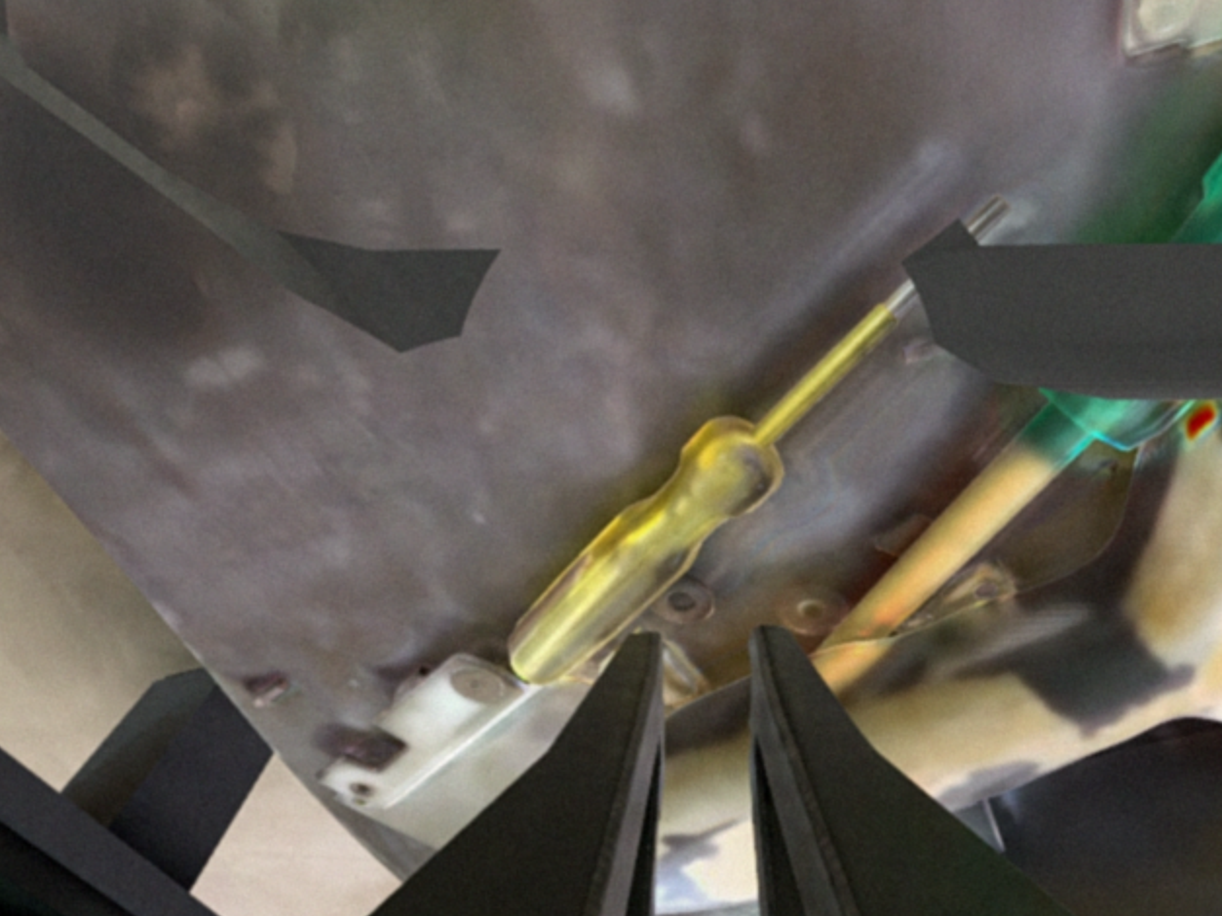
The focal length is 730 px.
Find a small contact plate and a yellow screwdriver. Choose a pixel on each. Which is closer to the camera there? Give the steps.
Small contact plate: pixel (1195, 8), depth ~ 9.5 cm
Yellow screwdriver: pixel (616, 575), depth ~ 13.4 cm
Comparison: 9.5 < 13.4
Closer: small contact plate
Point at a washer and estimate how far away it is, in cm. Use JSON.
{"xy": [696, 591], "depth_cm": 15.3}
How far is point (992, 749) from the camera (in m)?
0.134
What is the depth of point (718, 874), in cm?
14.8
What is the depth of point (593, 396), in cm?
13.1
